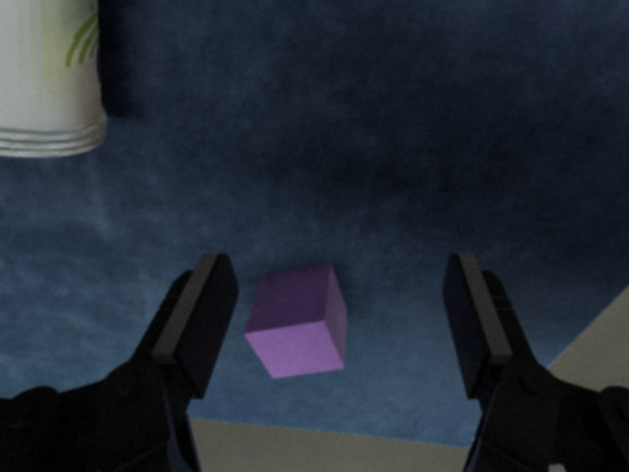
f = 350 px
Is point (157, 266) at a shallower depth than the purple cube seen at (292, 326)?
Nope

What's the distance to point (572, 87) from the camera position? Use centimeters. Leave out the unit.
15.9

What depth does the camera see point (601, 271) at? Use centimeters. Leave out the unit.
23.2

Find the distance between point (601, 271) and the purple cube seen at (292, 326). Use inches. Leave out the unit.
8.7

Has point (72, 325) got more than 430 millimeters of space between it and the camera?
Nope

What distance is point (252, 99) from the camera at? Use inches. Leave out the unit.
7.2

